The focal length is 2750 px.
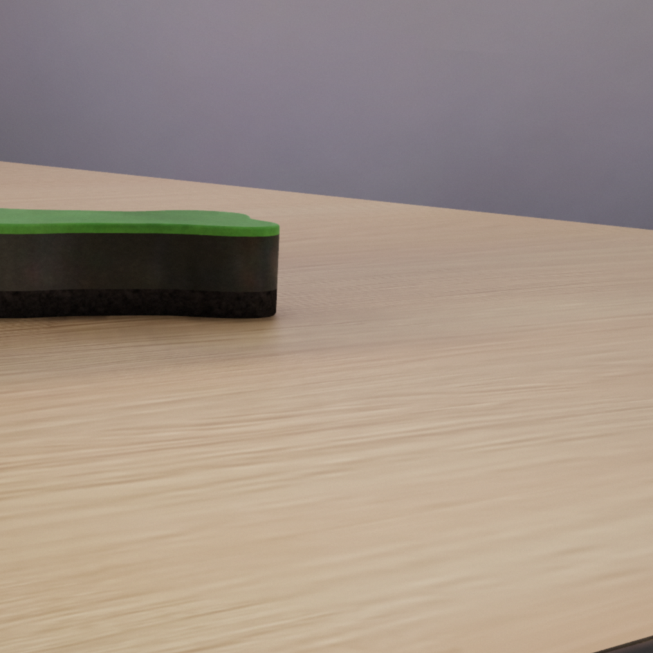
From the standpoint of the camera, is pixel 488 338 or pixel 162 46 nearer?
pixel 488 338

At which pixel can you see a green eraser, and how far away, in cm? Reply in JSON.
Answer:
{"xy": [47, 254], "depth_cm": 55.1}

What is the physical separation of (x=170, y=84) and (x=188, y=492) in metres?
0.700

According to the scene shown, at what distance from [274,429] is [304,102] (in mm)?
600

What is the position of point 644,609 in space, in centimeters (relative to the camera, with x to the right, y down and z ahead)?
(3.6, 3.2, 31.0)

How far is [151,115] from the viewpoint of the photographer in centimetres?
106.5

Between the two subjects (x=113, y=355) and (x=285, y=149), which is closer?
(x=113, y=355)

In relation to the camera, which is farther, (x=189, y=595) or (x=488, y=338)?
(x=488, y=338)

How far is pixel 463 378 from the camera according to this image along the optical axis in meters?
0.492

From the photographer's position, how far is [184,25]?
41.43 inches

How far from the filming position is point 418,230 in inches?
31.51

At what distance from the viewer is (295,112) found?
1020 mm

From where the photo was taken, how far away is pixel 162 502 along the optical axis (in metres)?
0.361

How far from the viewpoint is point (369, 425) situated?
43.4 centimetres

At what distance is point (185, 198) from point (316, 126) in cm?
13.9

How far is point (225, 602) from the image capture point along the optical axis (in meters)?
0.304

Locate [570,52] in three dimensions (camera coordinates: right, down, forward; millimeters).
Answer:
(84, -94, 942)

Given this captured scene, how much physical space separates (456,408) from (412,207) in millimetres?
436
